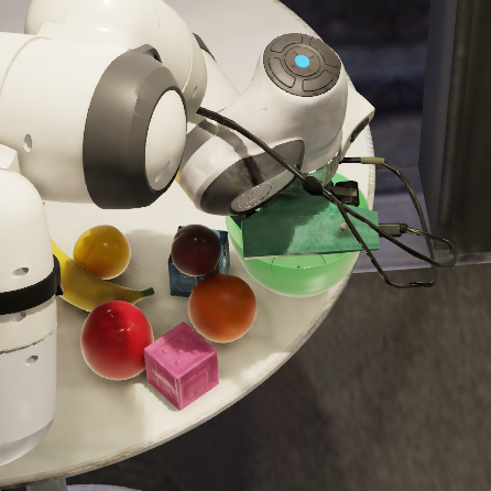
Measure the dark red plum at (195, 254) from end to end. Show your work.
Real size ≈ 5.4 cm
Endpoints: (195, 223), (195, 276)
Size in pixels = 276 - 223 = 53 px
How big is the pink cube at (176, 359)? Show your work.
Real size ≈ 7.3 cm
Endpoints: (161, 337), (202, 395)
Size in pixels = sqrt((202 - 161)^2 + (395 - 337)^2) = 71 px
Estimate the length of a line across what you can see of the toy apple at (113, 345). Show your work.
Real size ≈ 8.0 cm
Endpoints: (103, 377), (128, 302)
Size in pixels = sqrt((128 - 103)^2 + (377 - 302)^2) = 79 px
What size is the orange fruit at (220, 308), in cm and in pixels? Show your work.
Real size ≈ 7.0 cm
Endpoints: (198, 331), (246, 283)
Size in pixels = sqrt((246 - 198)^2 + (331 - 283)^2) = 68 px
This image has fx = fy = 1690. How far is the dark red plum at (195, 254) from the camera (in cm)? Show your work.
Distance from the camera = focal length * real size / size in pixels = 1690 * 5.4 / 53 = 172.2 cm
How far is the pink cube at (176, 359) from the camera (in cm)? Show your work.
Distance from the camera = focal length * real size / size in pixels = 1690 * 7.3 / 71 = 173.8 cm
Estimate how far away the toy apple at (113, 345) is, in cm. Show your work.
Distance from the camera = focal length * real size / size in pixels = 1690 * 8.0 / 79 = 171.1 cm
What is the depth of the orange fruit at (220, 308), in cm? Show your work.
Distance from the camera = focal length * real size / size in pixels = 1690 * 7.0 / 68 = 174.0 cm
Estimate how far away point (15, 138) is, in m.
1.122
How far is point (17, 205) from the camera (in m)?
1.093
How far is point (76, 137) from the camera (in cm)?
110.9
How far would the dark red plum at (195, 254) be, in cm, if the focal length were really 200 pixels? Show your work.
Distance from the camera = focal length * real size / size in pixels = 200 * 5.4 / 53 = 20.4 cm
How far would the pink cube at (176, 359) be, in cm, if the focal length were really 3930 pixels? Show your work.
Distance from the camera = focal length * real size / size in pixels = 3930 * 7.3 / 71 = 404.1 cm
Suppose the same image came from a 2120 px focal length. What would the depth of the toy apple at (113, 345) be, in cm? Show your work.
Distance from the camera = focal length * real size / size in pixels = 2120 * 8.0 / 79 = 214.7 cm
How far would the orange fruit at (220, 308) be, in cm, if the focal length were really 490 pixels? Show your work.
Distance from the camera = focal length * real size / size in pixels = 490 * 7.0 / 68 = 50.4 cm
